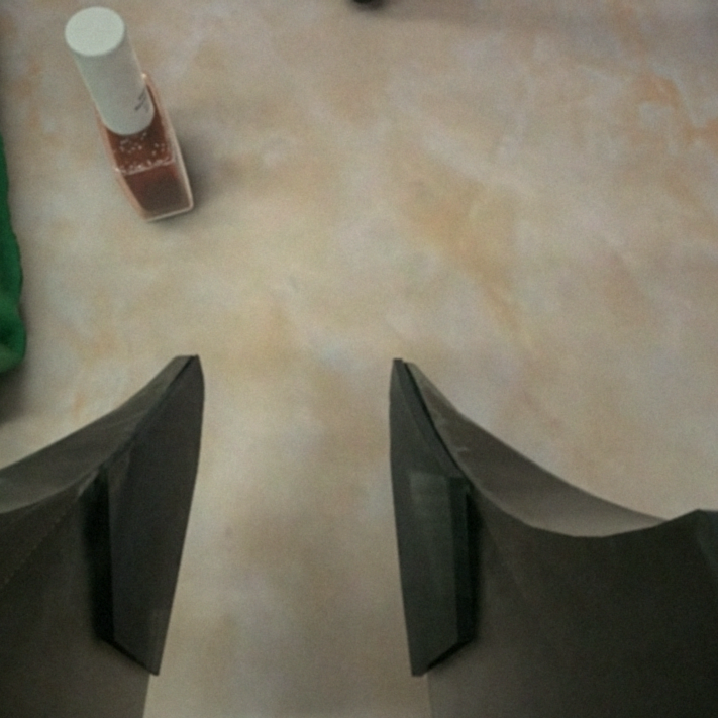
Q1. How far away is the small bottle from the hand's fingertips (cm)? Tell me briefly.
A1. Something like 9.1 centimetres.

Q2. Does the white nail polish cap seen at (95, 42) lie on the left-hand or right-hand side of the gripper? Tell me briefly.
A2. It's left for the white nail polish cap seen at (95, 42).

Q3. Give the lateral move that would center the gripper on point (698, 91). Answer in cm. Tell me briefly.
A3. Estimate: 14.1 centimetres right.

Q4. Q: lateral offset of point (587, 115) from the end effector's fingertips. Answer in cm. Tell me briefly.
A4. Maybe 9.9 centimetres right.

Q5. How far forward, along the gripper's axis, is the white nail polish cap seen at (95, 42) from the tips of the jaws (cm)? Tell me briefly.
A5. 7.8 centimetres forward.

